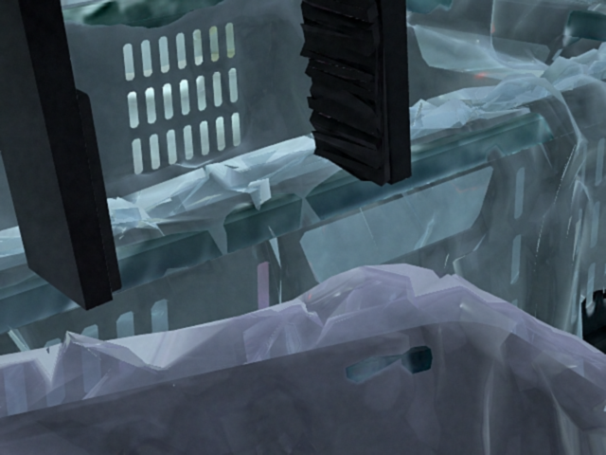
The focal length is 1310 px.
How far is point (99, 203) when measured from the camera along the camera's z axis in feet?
0.904

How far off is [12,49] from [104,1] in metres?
0.622

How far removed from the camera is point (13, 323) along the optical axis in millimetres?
404

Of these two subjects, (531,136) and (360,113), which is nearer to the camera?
(360,113)

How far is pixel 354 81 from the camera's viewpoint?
320mm

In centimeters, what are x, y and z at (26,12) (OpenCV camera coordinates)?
(-5.3, -4.1, 25.1)

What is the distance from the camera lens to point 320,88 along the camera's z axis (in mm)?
332

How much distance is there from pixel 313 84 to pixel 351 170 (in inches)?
0.94

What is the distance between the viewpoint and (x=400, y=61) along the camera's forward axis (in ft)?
1.029

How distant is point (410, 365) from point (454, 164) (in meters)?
0.196

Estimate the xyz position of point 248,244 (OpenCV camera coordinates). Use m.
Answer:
(-0.019, 0.006, 0.466)

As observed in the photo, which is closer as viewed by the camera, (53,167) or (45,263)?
(53,167)

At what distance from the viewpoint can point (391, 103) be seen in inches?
12.45

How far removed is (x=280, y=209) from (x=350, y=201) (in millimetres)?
37

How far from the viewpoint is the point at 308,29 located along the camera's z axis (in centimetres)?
32.7

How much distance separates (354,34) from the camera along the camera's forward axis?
1.024ft
